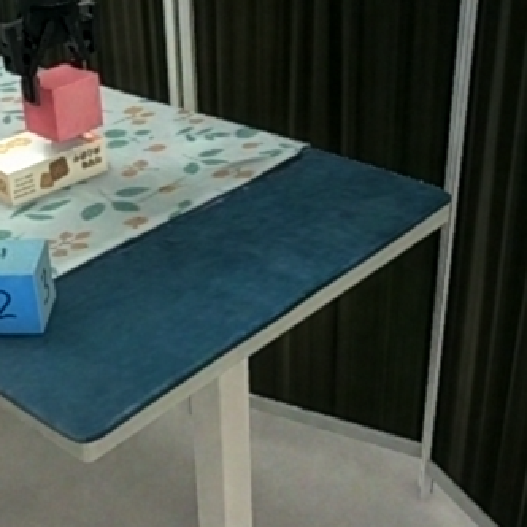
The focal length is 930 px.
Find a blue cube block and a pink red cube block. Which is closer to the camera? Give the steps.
Blue cube block: pixel (2, 273), depth ≈ 86.4 cm
Pink red cube block: pixel (62, 94), depth ≈ 110.5 cm
Depths: 86.4 < 110.5
Closer: blue cube block
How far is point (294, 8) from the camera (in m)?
1.388
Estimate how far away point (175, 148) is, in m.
1.255
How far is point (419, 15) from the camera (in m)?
1.292
